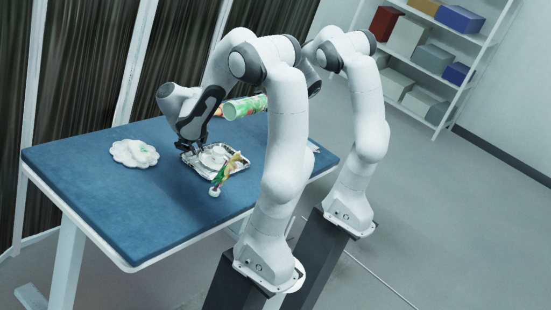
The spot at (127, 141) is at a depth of 1.94 m.
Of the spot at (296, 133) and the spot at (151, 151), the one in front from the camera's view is the spot at (296, 133).
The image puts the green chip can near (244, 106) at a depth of 1.92 m.
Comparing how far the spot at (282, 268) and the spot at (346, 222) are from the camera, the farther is the spot at (346, 222).
